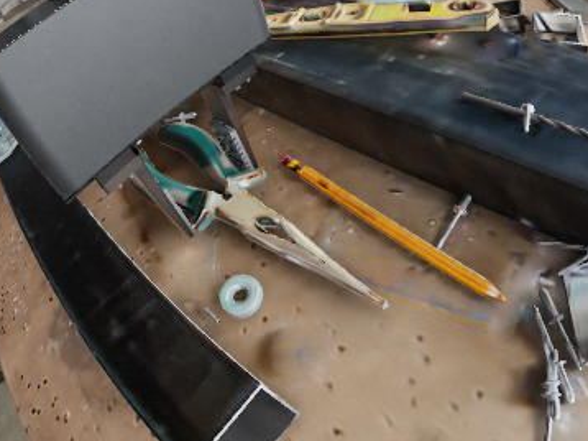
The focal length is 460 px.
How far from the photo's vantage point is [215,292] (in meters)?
0.257

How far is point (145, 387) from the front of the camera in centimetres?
18.1

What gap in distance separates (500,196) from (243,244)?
5.80 inches

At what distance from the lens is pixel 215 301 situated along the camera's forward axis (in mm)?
252

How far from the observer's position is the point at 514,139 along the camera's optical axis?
19.7cm

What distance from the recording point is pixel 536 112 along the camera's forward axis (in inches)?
7.97

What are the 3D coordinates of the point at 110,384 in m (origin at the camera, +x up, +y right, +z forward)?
(-0.093, -0.107, 0.239)

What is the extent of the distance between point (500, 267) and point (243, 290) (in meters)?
0.135

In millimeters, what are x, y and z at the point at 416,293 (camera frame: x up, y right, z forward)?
(-36, 58, 216)

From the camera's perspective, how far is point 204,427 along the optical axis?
0.534 ft

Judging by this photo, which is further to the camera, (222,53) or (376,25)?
(376,25)

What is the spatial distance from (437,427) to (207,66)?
19.8cm

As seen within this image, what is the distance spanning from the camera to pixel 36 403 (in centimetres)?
24.5

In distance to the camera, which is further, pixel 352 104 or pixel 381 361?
pixel 352 104

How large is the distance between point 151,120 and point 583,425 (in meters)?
0.235

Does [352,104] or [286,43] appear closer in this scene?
[352,104]

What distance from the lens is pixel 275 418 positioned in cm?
19.8
